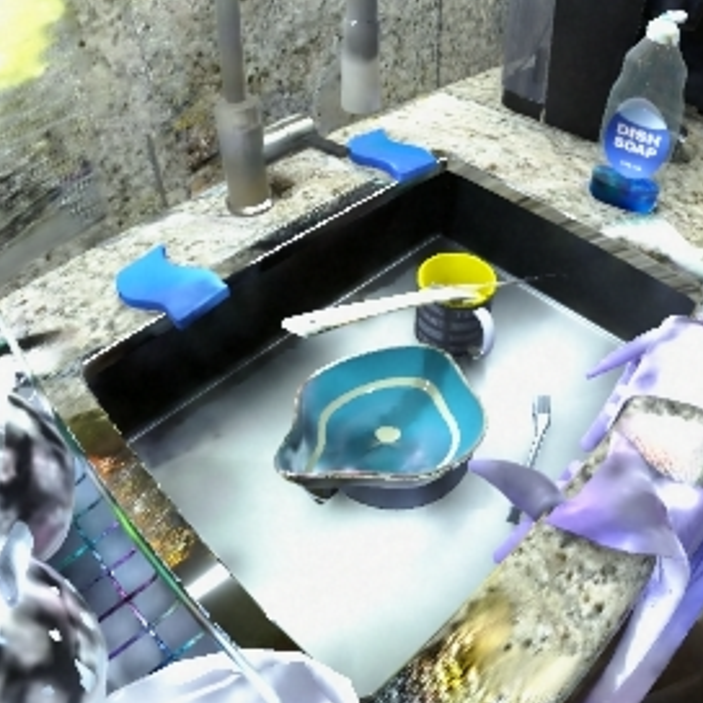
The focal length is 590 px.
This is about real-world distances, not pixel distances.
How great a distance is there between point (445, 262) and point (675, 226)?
283 mm

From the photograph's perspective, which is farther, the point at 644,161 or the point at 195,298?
the point at 644,161

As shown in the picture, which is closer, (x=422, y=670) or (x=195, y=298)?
(x=422, y=670)

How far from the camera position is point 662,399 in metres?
0.45

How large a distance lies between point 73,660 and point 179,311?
347 millimetres

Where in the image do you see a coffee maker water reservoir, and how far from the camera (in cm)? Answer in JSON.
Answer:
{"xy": [520, 47], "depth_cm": 71.8}

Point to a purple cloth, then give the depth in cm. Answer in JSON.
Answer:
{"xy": [678, 515], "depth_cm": 37.5}

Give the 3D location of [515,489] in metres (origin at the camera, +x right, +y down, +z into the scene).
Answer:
(0.117, 0.102, 0.408)

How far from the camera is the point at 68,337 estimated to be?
1.677 ft

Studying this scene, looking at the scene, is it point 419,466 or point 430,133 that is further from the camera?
point 430,133

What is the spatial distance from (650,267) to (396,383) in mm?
305

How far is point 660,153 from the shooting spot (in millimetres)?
561

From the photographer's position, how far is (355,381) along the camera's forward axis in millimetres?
618

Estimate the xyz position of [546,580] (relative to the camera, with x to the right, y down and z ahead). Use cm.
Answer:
(12.5, 15.4, 35.5)

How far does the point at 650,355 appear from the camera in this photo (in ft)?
1.58

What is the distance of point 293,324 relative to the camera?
1.516 feet

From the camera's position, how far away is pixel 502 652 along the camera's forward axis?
12.78 inches

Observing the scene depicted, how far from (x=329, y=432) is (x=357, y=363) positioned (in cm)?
8.0

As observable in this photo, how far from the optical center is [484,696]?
1.007ft
